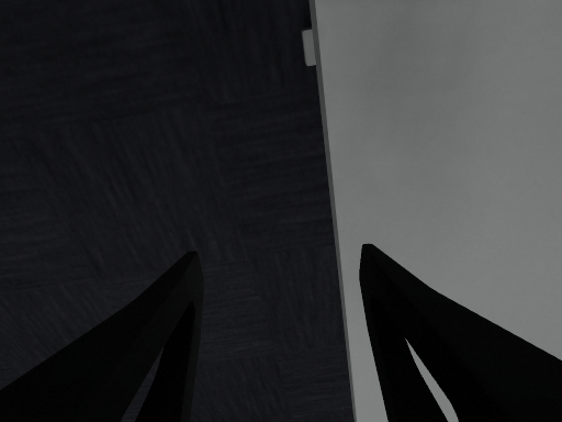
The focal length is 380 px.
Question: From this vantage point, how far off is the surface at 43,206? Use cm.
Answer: 106.8 cm

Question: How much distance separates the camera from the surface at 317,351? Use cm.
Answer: 149.1 cm

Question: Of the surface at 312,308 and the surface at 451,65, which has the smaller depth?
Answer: the surface at 451,65

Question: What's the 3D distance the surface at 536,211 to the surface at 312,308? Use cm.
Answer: 118.2 cm

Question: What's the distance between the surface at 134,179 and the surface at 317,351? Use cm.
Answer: 94.5 cm

